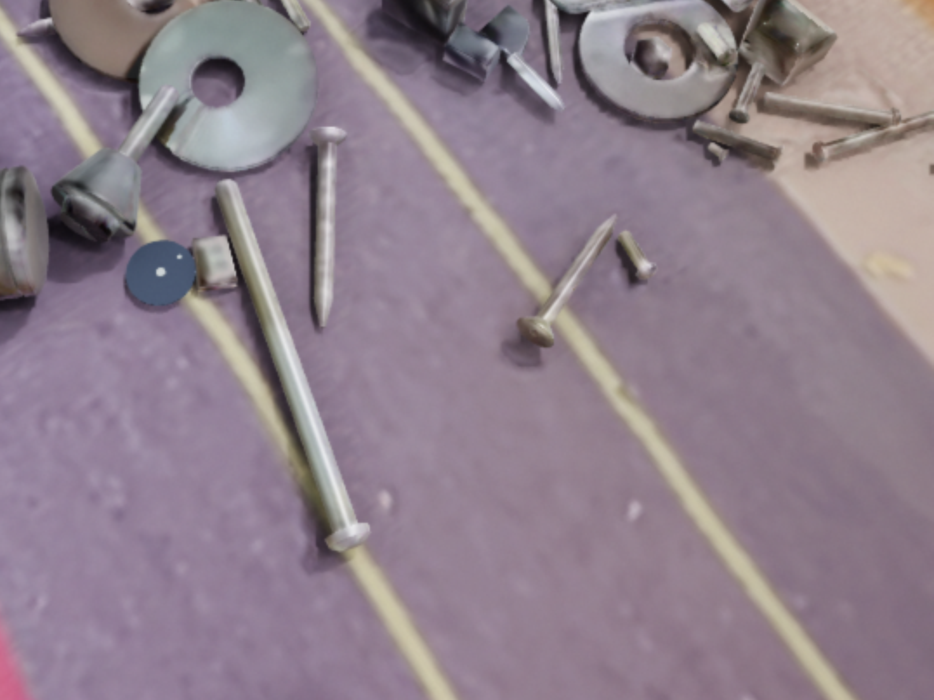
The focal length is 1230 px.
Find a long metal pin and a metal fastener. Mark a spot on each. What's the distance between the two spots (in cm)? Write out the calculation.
Long metal pin: at (285, 367), depth: about 17.5 cm
Metal fastener: at (325, 250), depth: about 18.4 cm
Difference in the image plane: about 1.7 cm
Depth difference = 18.4 - 17.5 = 0.9 cm
Total distance = sqrt(difference in the image plane^2 + depth difference^2) = sqrt(1.7^2 + 0.9^2) = 1.9 cm
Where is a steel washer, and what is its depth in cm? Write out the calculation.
Location: (681, 92)
Edge pixels: (587, 77), (735, 43)
Apparent span = sqrt((735 - 587)^2 + (77 - 43)^2) = 152 px
Real span: about 2.6 cm
Depth = focal length * real span / apparent span = 1230 * 2.6 / 152 = 21.0 cm
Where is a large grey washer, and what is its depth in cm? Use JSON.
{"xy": [280, 96], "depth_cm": 19.5}
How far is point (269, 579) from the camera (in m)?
0.167
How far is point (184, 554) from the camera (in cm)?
16.8
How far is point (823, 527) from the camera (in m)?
0.172
